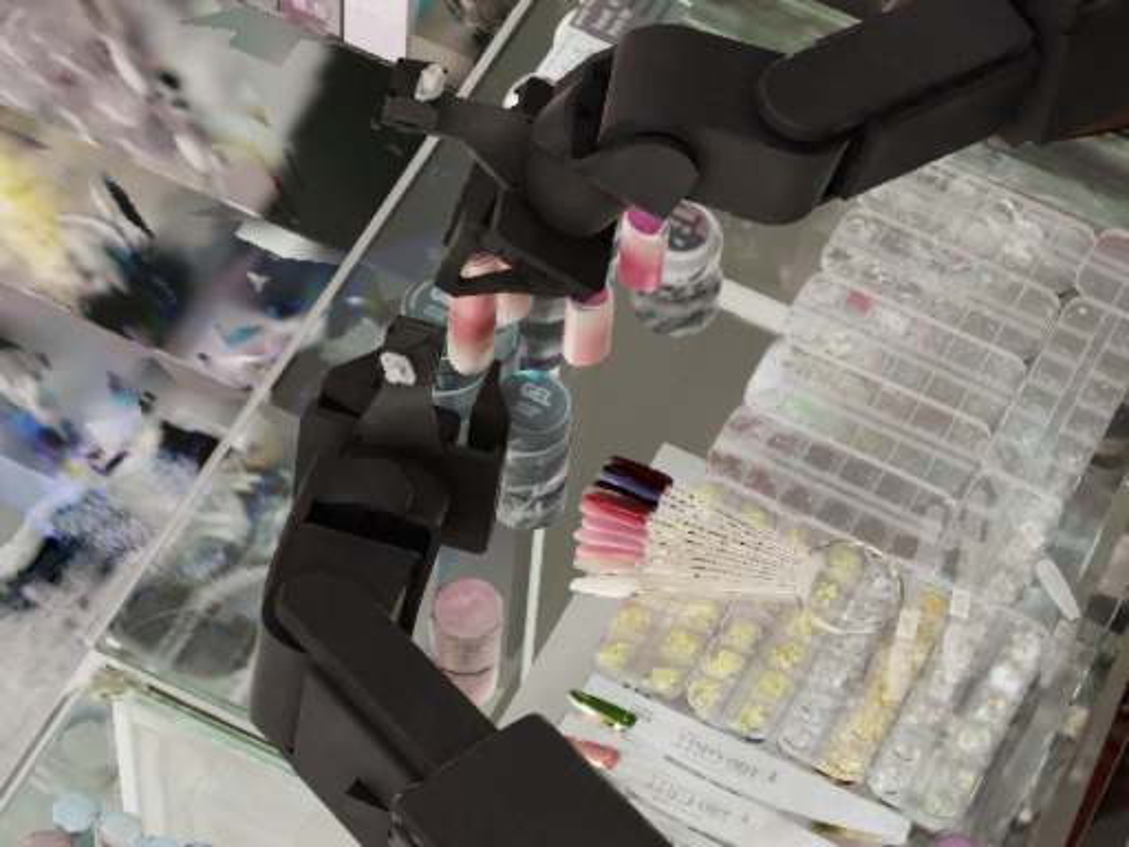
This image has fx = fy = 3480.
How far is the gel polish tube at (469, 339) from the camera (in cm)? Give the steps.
True span ≈ 2.5 cm
Edges: (448, 339), (496, 339)
Span in pixels = 496 − 448 = 48 px
Distance = focal length × true span ÷ span in pixels = 3480 × 2.5 ÷ 48 = 181.2 cm
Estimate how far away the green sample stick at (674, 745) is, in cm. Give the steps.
True span ≈ 12.3 cm
Edges: (567, 692), (789, 803)
Span in pixels = √((789 − 567)² + (803 − 692)²) = 248 px
Distance = focal length × true span ÷ span in pixels = 3480 × 12.3 ÷ 248 = 172.6 cm
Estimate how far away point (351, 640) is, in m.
1.576
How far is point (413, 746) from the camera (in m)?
1.525
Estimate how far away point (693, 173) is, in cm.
161.6
